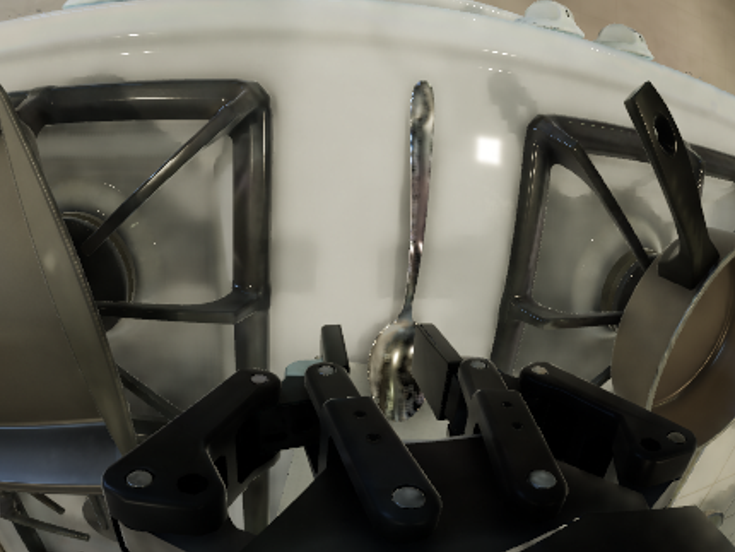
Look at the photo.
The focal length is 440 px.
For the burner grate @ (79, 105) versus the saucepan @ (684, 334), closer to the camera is the burner grate.
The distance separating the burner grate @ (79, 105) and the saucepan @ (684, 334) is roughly 421 mm.
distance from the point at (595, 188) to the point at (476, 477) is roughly 197 mm
